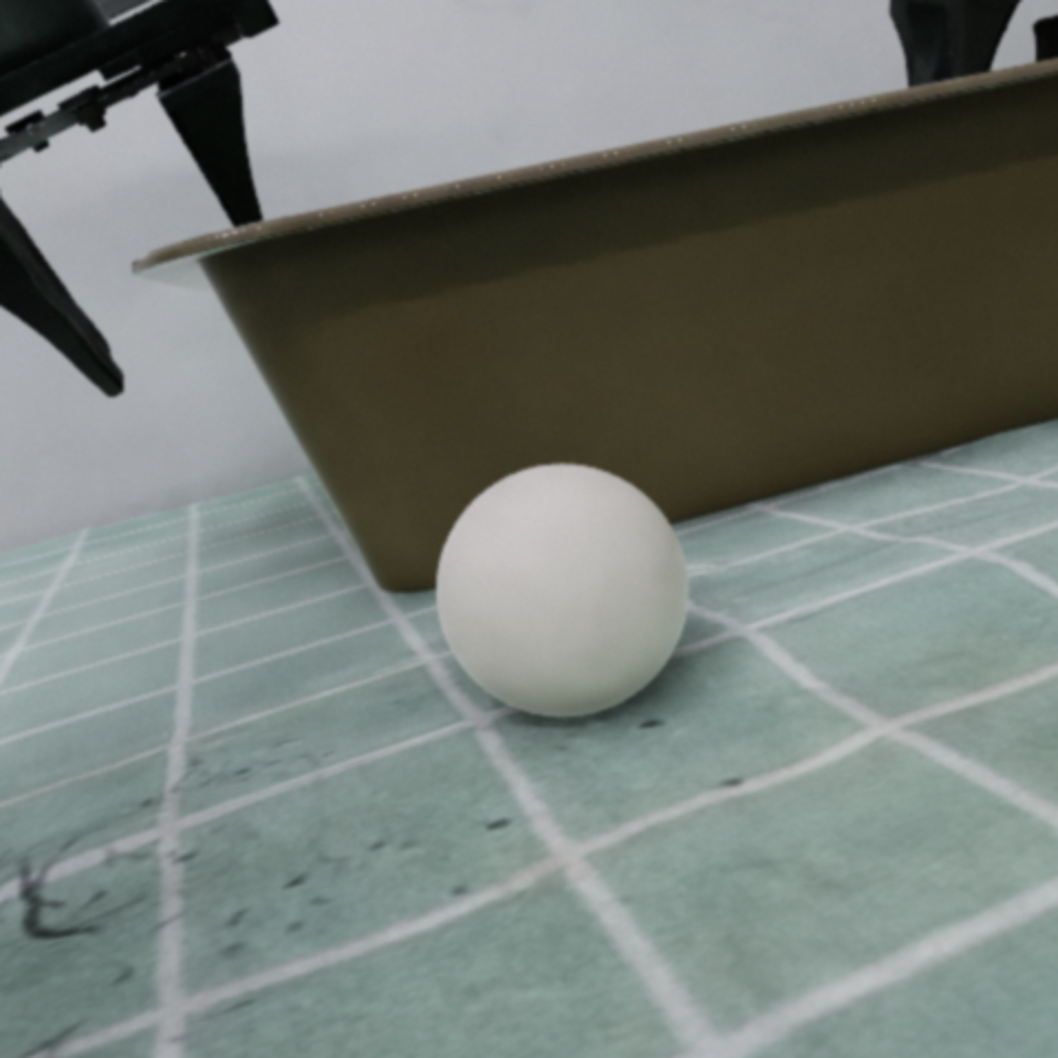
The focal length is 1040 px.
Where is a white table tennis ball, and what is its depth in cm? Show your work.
Position in the image: (571, 585)
Opposite edges: (436, 590), (687, 590)
Span in pixels = 687 − 436 = 251 px
Physical span ≈ 3.8 cm
Distance = focal length × physical span ÷ span in pixels = 1040 × 3.8 ÷ 251 = 15.7 cm
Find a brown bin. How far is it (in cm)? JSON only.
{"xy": [567, 285], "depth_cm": 23.3}
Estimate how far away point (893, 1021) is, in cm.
9.3
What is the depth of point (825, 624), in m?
0.17
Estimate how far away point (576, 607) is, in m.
0.15
